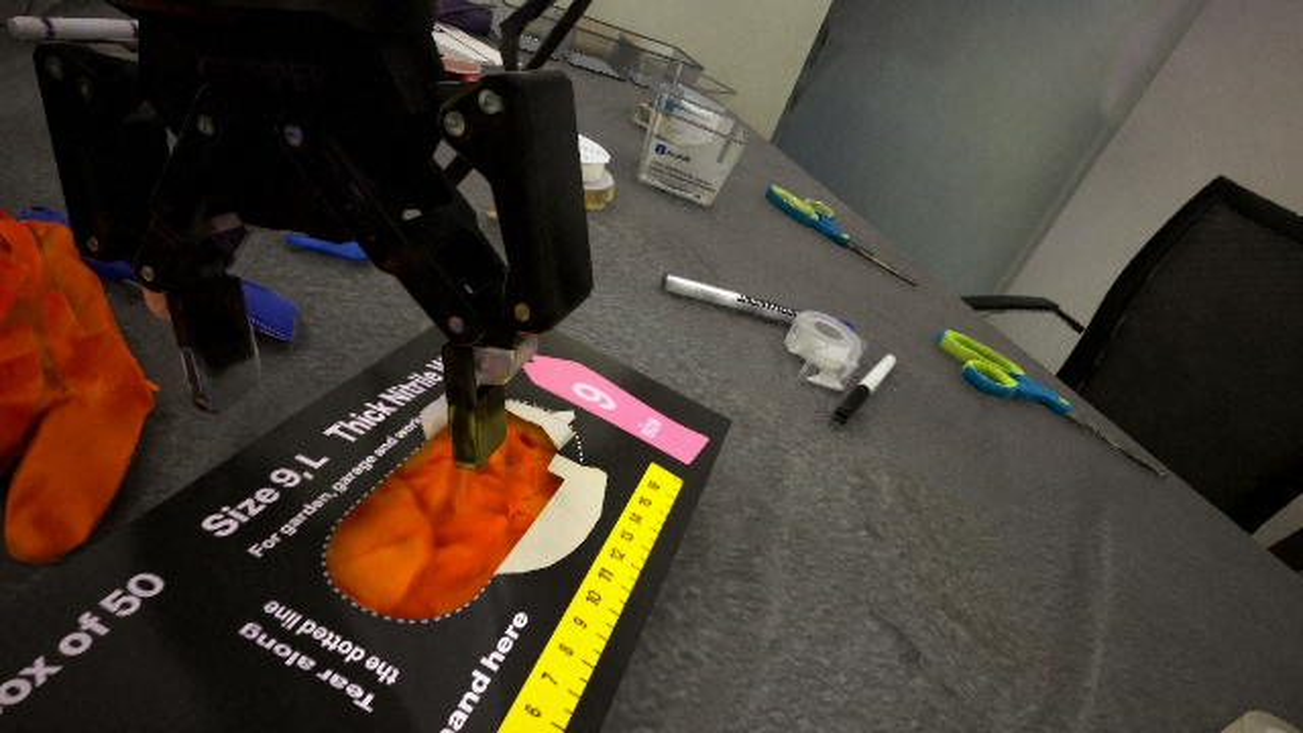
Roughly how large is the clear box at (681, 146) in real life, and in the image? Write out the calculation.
True size ≈ 9.0 cm
Opposite edges: (647, 133), (732, 167)
Size in pixels = √((732 − 647)² + (167 − 133)²) = 92 px
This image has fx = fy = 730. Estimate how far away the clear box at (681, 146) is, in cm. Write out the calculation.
Distance from the camera = focal length × true size / size in pixels = 730 × 9.0 / 92 = 71.4 cm
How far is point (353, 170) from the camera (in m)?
0.17
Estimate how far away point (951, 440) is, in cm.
51.7
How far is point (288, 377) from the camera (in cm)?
33.2
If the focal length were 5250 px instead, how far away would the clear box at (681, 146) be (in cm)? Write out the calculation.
Distance from the camera = focal length × true size / size in pixels = 5250 × 9.0 / 92 = 513.6 cm
